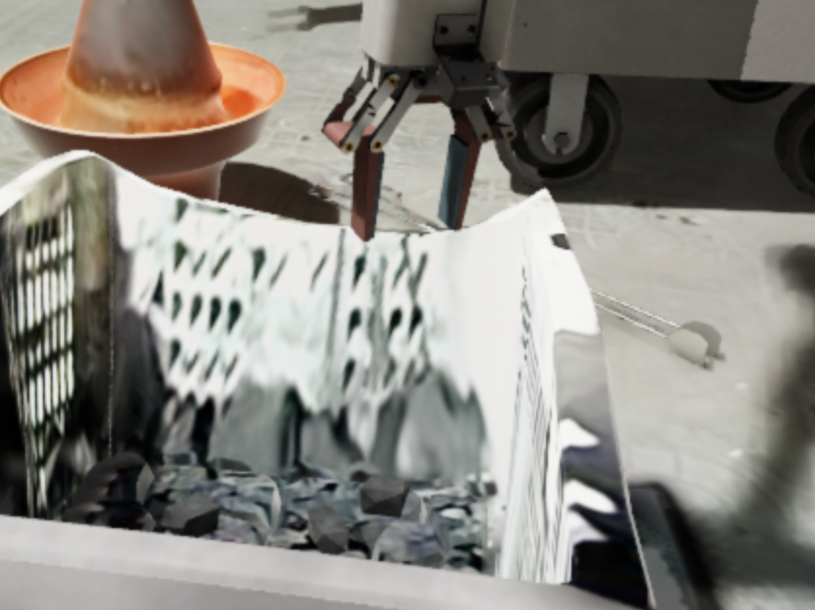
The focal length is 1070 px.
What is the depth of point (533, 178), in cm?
140.1
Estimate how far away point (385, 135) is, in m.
0.627
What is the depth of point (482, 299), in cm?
77.7
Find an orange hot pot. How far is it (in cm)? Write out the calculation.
Location: (199, 106)
Opposite edges: (75, 29), (237, 154)
Size in the image = √((237 - 75)² + (154 - 29)²) = 205 px
Real size ≈ 21.7 cm
Distance from the camera = focal length × real size / size in the image = 1070 × 21.7 / 205 = 113.3 cm
